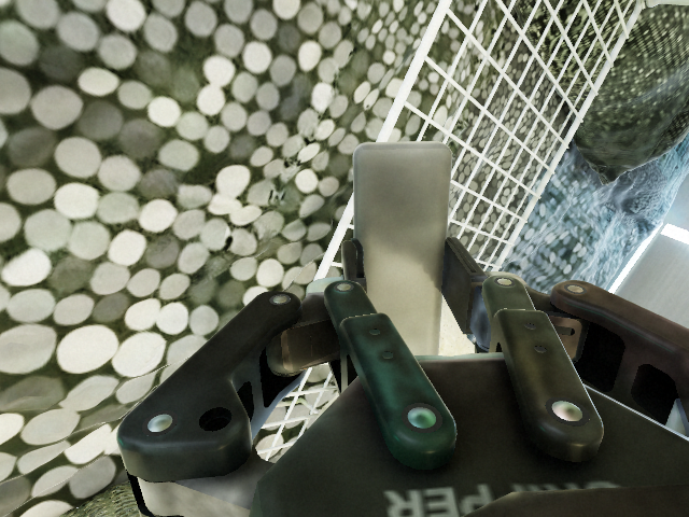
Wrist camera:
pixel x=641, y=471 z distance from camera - 0.07 metres
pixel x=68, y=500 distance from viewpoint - 0.44 metres
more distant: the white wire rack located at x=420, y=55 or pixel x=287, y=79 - pixel x=287, y=79
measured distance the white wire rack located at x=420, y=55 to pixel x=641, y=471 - 0.24 metres
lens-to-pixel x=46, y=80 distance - 0.28 metres
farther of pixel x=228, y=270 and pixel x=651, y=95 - pixel x=651, y=95
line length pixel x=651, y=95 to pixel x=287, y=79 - 0.48 metres
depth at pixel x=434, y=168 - 0.15 metres
